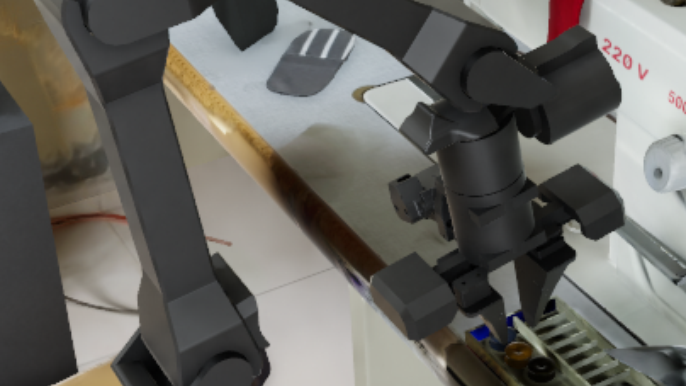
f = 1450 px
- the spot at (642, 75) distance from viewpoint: 107.8 cm
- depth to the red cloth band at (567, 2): 113.6 cm
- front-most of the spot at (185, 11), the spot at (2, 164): the spot at (185, 11)
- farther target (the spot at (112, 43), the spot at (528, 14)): the spot at (528, 14)
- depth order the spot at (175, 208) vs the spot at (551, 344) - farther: the spot at (551, 344)
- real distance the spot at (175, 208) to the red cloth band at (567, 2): 41.9 cm
